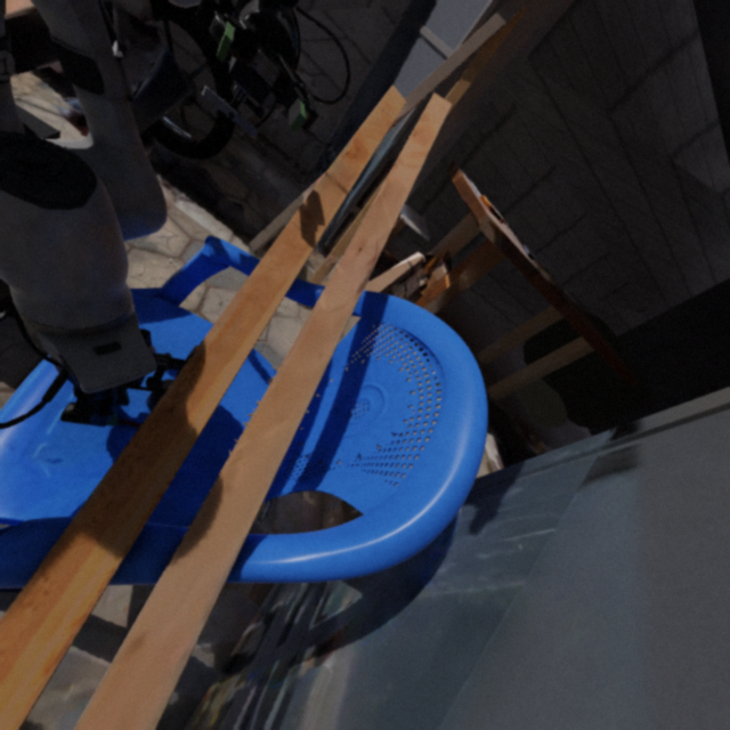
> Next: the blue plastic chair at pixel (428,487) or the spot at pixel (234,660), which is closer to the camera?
the blue plastic chair at pixel (428,487)
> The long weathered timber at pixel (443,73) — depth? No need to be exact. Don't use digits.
one hundred thirty-one centimetres
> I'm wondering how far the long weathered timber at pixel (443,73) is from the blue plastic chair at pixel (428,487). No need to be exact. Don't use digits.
one hundred seventy-one centimetres
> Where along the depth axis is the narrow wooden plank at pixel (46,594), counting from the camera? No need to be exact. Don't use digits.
twenty-three centimetres
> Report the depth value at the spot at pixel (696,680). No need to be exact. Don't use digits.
twenty-two centimetres
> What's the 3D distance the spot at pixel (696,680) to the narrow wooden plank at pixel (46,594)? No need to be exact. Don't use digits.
forty-eight centimetres
